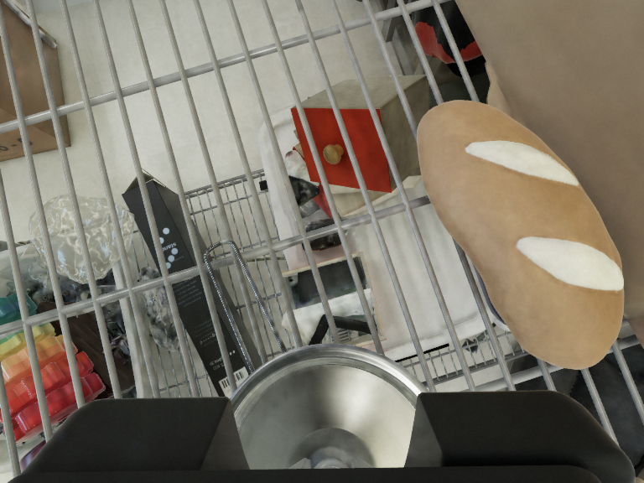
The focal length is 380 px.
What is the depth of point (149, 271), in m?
0.785
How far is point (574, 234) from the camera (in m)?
0.158
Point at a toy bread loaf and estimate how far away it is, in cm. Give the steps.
Position in the image: (471, 146)
Edge pixels: (448, 101), (605, 355)
Apparent size = sqrt((605 - 448)**2 + (355 - 101)**2) = 299 px
Actual size ~ 13.4 cm
Distance = focal length * actual size / apparent size = 380 * 13.4 / 299 = 17.0 cm
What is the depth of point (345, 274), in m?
0.578
